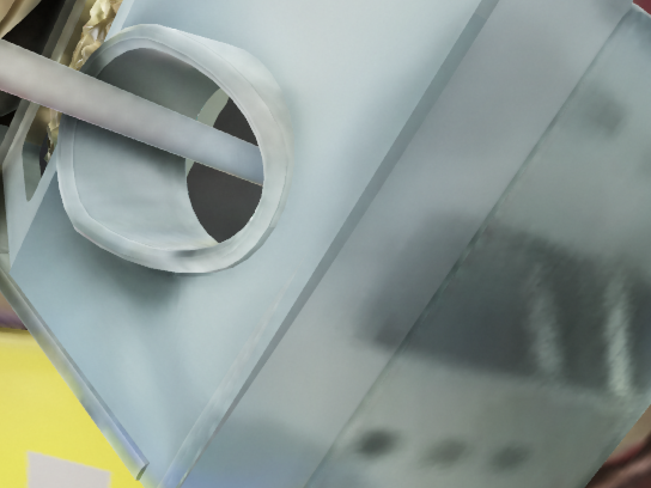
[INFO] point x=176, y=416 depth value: 91 mm
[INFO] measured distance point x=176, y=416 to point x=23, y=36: 72 mm
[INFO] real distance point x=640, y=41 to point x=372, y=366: 42 mm
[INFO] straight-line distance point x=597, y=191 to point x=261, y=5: 40 mm
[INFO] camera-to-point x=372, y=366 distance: 88 mm
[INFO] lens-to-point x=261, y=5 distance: 84 mm
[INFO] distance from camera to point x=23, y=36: 133 mm
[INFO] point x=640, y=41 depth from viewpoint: 75 mm
